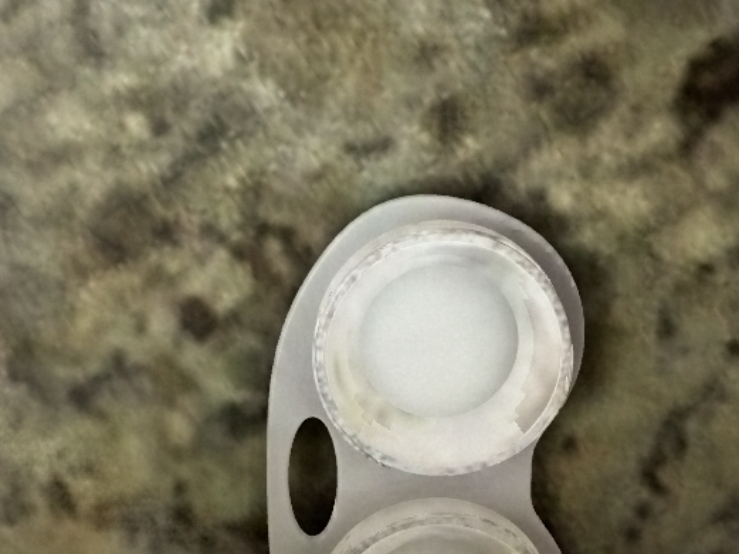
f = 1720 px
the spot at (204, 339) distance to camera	0.197 m
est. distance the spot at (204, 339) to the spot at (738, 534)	0.068 m
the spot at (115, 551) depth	0.203 m
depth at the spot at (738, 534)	0.206 m
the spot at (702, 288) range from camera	0.198 m
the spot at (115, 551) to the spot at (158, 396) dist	0.020 m
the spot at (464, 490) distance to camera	0.194 m
